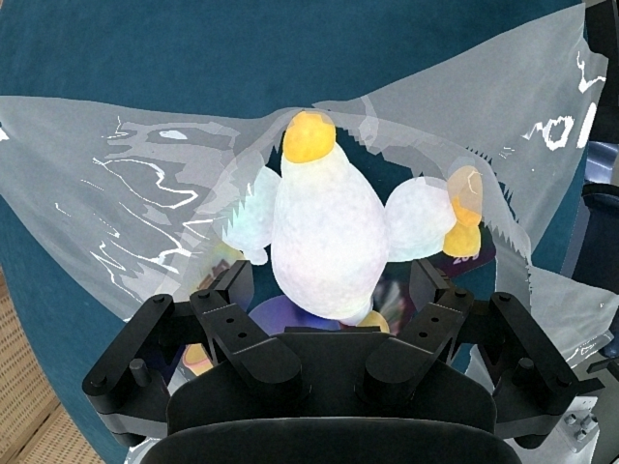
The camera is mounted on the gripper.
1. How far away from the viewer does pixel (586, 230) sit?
about 0.289 m
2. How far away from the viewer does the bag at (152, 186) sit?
about 0.118 m
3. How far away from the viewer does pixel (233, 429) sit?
about 0.027 m
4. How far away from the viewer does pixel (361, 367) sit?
about 0.069 m
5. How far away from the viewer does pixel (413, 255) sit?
about 0.153 m
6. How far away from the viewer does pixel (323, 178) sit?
about 0.127 m
